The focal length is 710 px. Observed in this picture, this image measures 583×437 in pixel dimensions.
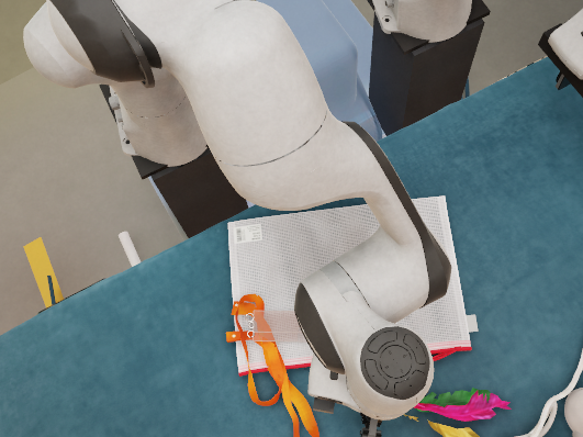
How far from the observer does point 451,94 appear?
1.452 m

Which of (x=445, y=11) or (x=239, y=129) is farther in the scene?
(x=445, y=11)

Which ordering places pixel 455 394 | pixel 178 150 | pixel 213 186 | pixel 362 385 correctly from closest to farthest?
pixel 362 385
pixel 455 394
pixel 178 150
pixel 213 186

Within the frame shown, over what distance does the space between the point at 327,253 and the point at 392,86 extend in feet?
1.529

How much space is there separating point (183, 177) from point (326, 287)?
538 millimetres

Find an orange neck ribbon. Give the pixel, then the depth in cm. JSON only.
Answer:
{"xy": [275, 360], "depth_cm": 104.9}

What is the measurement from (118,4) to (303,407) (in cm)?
67.5

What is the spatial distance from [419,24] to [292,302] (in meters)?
0.523

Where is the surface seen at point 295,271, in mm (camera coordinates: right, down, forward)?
(7, 83, 1100)

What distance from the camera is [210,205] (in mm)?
1372

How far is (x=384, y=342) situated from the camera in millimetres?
696

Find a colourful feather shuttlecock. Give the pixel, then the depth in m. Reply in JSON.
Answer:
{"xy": [469, 411], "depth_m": 1.000}

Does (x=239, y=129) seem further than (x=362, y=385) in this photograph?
No

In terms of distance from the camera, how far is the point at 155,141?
112.6 centimetres

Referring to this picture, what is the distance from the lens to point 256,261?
3.654 ft

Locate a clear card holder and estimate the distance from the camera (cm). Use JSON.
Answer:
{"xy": [277, 323], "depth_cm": 106.8}

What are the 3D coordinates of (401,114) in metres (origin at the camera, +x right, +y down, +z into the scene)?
(0.224, -0.212, 1.446)

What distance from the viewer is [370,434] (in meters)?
0.902

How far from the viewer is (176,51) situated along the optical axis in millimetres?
559

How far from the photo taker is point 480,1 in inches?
49.26
